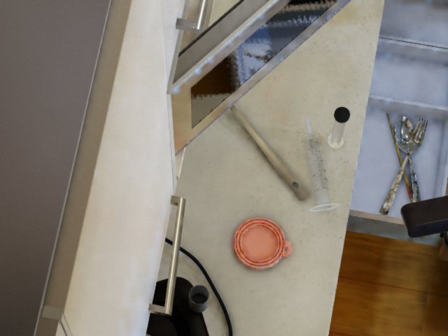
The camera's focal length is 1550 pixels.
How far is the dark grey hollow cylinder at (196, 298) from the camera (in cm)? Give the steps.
Real size ≈ 3.0 cm
Edge pixels: (189, 298), (208, 298)
Size in the image = 208 - 189 = 19 px
Distance from the camera = focal length · real size / size in the image = 1550 · 3.0 / 19 = 244.7 cm
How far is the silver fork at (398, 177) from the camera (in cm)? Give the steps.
Real size ≈ 20.2 cm
Edge pixels: (382, 214), (425, 120)
Size in the image = √((425 - 382)² + (214 - 120)²) = 103 px
Distance from the camera = focal length · real size / size in the image = 1550 · 20.2 / 103 = 304.0 cm
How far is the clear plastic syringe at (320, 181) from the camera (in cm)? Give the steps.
Real size ≈ 13.8 cm
Edge pixels: (317, 134), (323, 209)
Size in the image = √((323 - 317)² + (209 - 134)²) = 75 px
Distance from the camera = focal length · real size / size in the image = 1550 · 13.8 / 75 = 285.2 cm
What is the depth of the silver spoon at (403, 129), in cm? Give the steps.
Real size ≈ 6.0 cm
Edge pixels: (399, 147), (407, 118)
Size in the image = √((407 - 399)² + (147 - 118)²) = 30 px
Distance from the camera = focal length · real size / size in the image = 1550 · 6.0 / 30 = 310.0 cm
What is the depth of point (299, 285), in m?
2.754
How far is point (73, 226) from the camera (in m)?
1.326
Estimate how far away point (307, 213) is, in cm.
279.6
